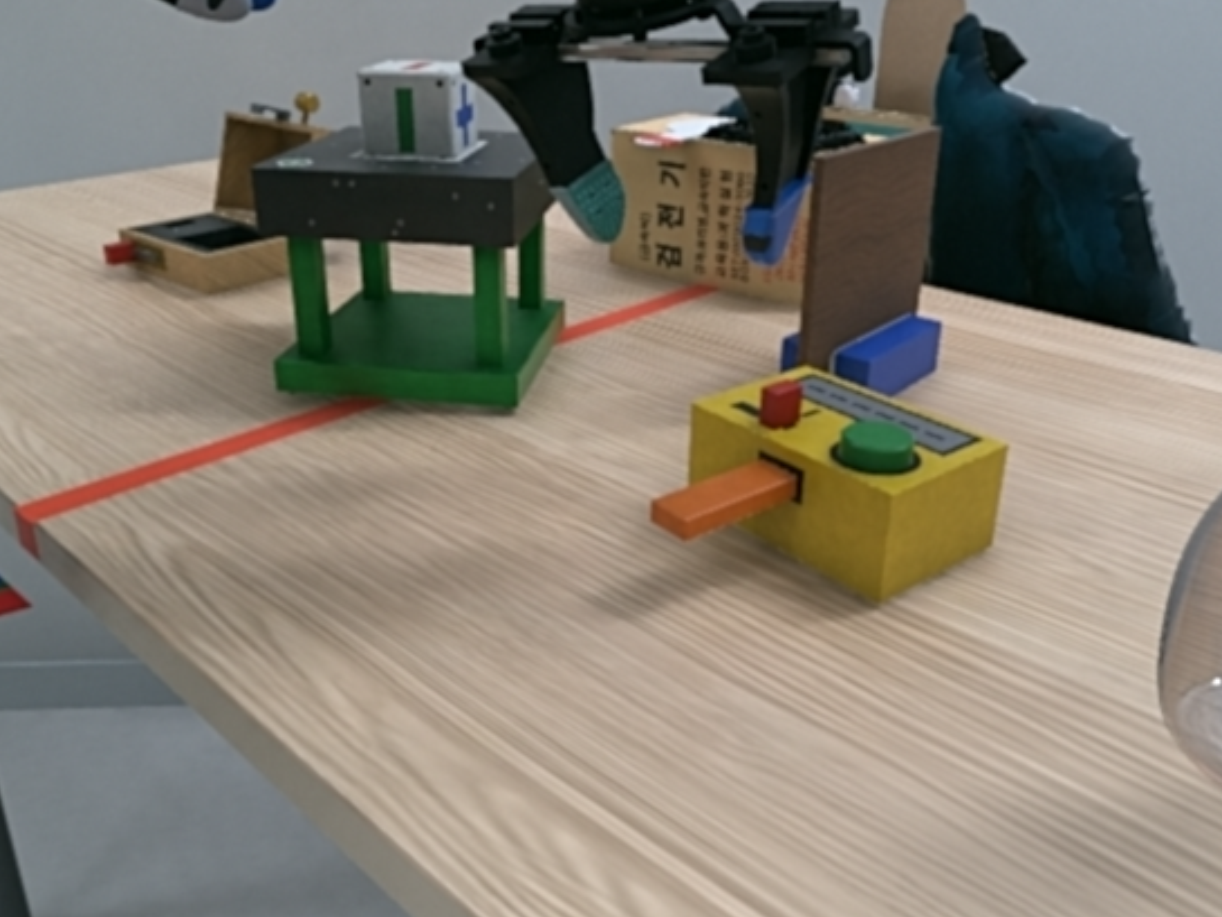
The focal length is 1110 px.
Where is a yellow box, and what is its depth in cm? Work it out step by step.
Location: (855, 480)
Endpoints: (690, 426), (992, 542)
Size in pixels = √((992 - 690)² + (542 - 426)²) = 324 px
True size ≈ 12.7 cm
Distance from the camera = focal length · true size / size in pixels = 1110 · 12.7 / 324 = 43.5 cm
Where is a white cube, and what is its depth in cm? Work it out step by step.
Location: (411, 110)
Endpoints: (361, 109), (474, 109)
Size in pixels = 474 - 361 = 113 px
True size ≈ 6.0 cm
Distance from the camera = focal length · true size / size in pixels = 1110 · 6.0 / 113 = 58.9 cm
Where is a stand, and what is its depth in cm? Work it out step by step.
Location: (395, 348)
Endpoints: (403, 401), (411, 156)
Size in pixels = √((411 - 403)² + (401 - 156)²) = 245 px
True size ≈ 12.2 cm
Distance from the camera = focal length · true size / size in pixels = 1110 · 12.2 / 245 = 55.3 cm
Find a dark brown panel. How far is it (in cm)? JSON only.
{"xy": [848, 243], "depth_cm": 55.3}
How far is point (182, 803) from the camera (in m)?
1.38
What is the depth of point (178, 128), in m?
1.25
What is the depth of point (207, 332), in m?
0.68
